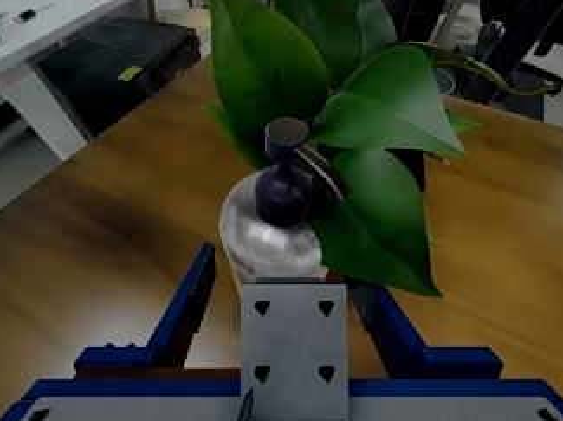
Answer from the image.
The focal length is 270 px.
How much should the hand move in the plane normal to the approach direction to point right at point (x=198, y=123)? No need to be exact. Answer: Approximately 4 inches left and 3 inches up.
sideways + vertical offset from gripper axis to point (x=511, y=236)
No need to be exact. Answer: Move the gripper 9 inches right and 1 inch down.
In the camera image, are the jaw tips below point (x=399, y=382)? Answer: No.
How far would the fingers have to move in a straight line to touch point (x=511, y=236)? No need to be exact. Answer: approx 10 inches
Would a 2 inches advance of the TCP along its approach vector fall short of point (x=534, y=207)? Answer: Yes.
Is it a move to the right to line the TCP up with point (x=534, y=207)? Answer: Yes.
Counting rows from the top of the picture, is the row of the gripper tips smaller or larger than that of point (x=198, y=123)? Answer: The row number is larger for the gripper tips.
